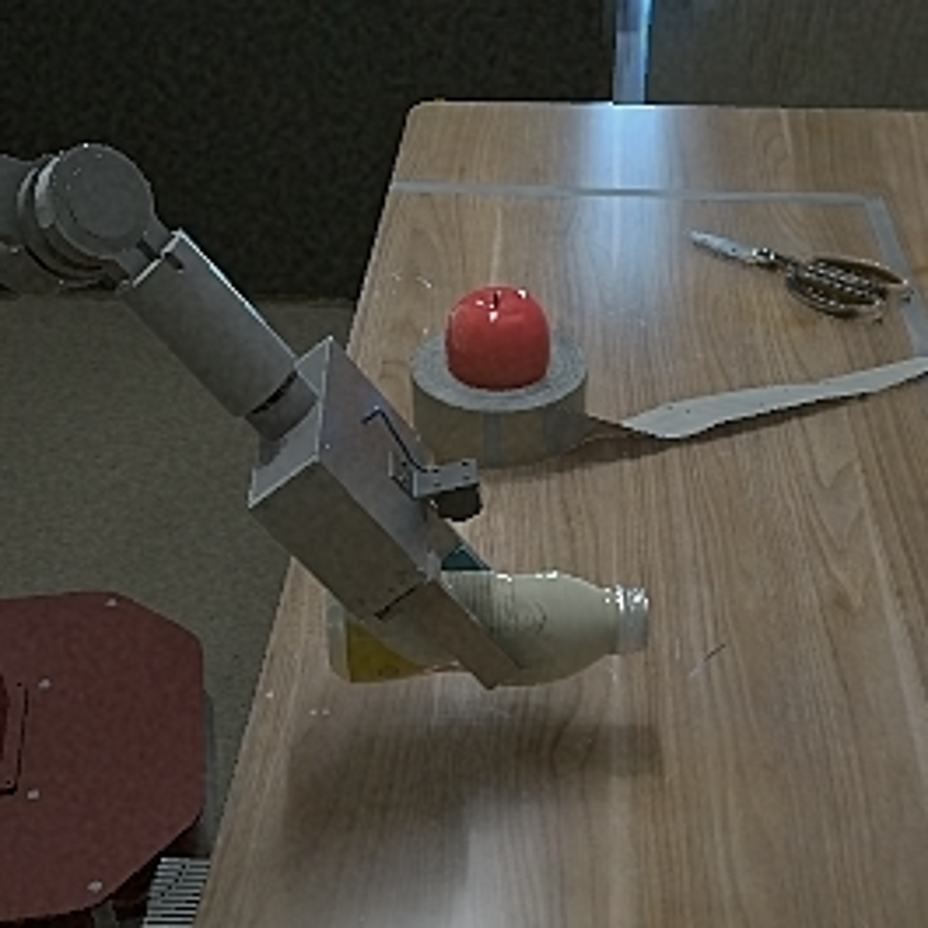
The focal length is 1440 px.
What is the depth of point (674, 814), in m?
0.796
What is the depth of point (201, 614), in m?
2.267
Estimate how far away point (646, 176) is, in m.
1.402
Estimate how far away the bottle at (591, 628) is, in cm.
81.2
